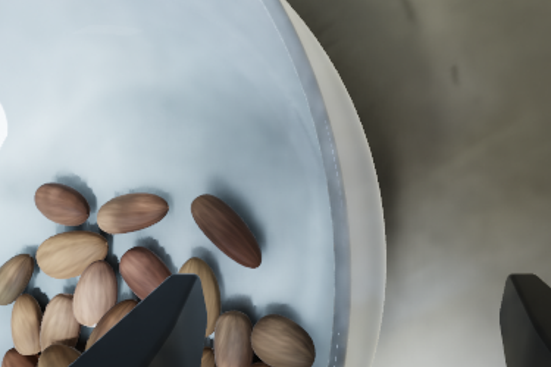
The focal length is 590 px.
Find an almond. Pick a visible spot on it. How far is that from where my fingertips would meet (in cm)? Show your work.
Where the fingertips would meet: at (353, 298), depth ≈ 9.6 cm
Almond: at (6, 281), depth ≈ 18.9 cm
Ahead = object depth - fingertip depth = 18.9 - 9.6 = 9.3 cm
Right of the fingertips ≈ -11.0 cm
Down from the fingertips ≈ 0.7 cm
Total distance = sqrt(ahead^2 + right^2 + down^2) = sqrt(9.3^2 + (-11.0)^2 + 0.7^2) = 14.4 cm
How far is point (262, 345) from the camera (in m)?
0.159
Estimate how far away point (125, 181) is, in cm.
18.4
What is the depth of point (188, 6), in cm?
16.3
